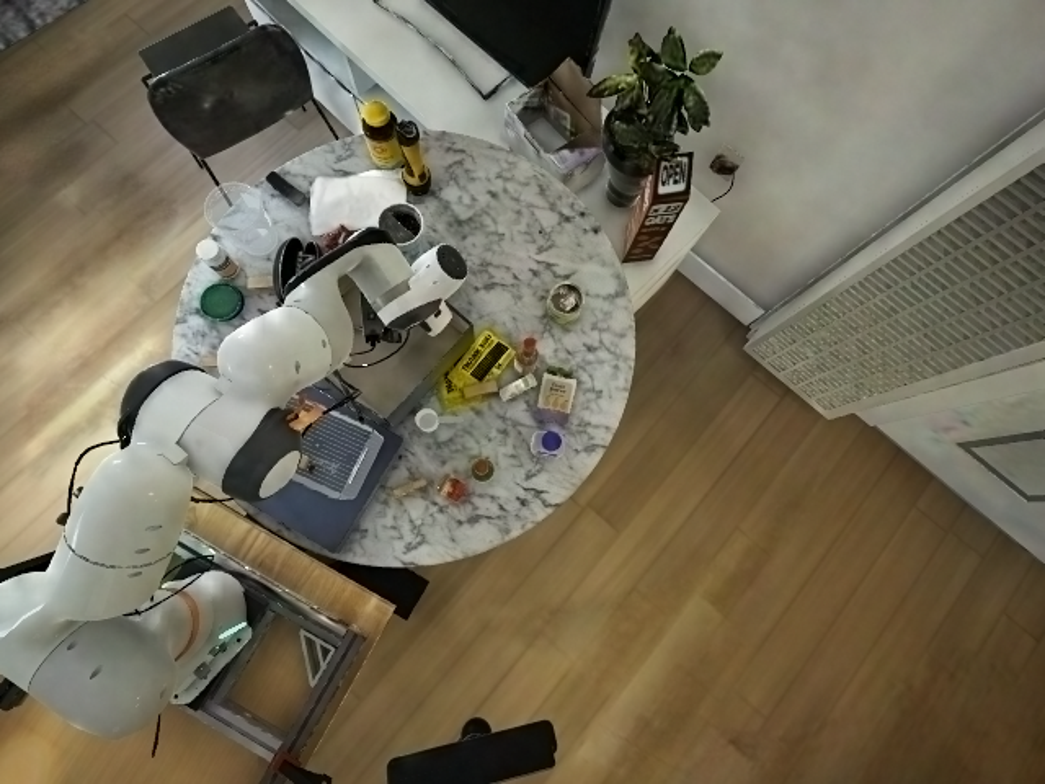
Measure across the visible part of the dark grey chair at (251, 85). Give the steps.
True size: about 42.4 cm
Edges: (161, 125), (306, 62)
Size in pixels = sqrt((306 - 161)^2 + (125 - 62)^2) = 158 px
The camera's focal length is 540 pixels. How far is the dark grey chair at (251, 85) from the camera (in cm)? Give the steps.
Distance from the camera = focal length * true size / size in pixels = 540 * 42.4 / 158 = 144.9 cm
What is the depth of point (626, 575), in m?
1.885
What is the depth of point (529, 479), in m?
1.197
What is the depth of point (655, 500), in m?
1.947
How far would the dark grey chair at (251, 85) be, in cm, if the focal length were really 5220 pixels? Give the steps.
Distance from the camera = focal length * true size / size in pixels = 5220 * 42.4 / 158 = 1400.8 cm
